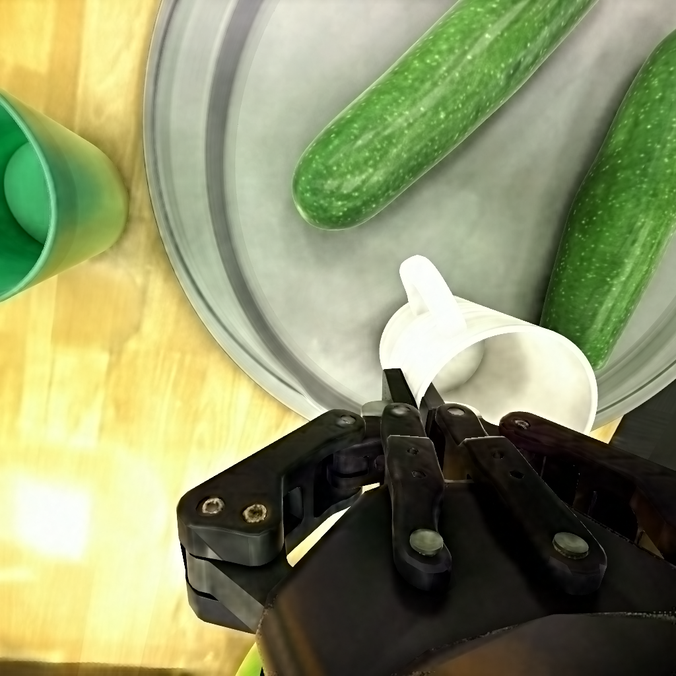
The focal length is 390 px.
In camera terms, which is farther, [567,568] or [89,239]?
[89,239]

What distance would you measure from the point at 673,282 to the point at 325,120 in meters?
0.236

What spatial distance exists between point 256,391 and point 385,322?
8.7cm

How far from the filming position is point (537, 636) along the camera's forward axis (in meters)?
0.036

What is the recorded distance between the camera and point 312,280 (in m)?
0.216

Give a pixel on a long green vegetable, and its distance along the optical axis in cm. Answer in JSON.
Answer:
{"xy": [346, 196], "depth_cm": 16.4}

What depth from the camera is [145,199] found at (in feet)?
0.643

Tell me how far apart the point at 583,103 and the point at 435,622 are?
25.1 centimetres

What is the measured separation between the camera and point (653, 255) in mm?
190

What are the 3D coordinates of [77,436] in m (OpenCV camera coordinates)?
(-0.153, 0.057, 0.229)

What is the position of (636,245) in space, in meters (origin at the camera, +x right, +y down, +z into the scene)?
(0.144, -0.045, 0.189)

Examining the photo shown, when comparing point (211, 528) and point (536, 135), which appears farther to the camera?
point (536, 135)

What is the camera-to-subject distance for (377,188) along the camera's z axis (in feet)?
0.541

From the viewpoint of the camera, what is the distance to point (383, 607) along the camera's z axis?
6.4cm

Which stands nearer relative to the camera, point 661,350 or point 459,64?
point 459,64

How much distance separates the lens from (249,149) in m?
0.193

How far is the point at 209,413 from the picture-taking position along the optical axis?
0.772 feet

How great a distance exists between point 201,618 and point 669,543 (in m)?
0.100
